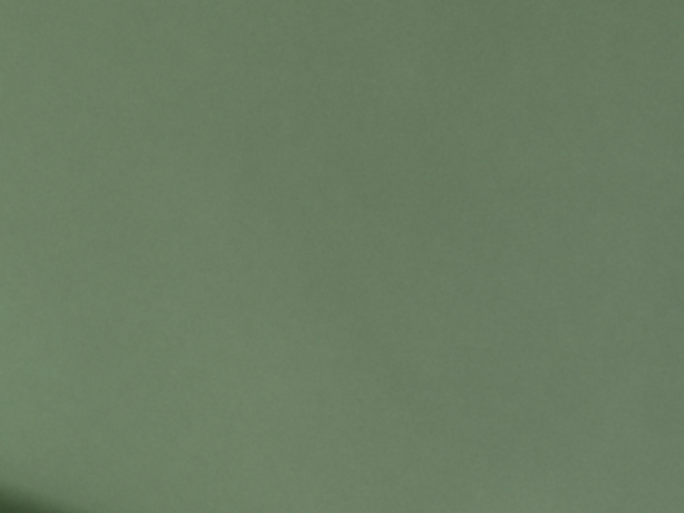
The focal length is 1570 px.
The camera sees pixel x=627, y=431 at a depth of 26 cm.
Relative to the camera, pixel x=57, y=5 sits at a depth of 28 cm.
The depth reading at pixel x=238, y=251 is 28 cm.
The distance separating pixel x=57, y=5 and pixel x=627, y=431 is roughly 12 cm.
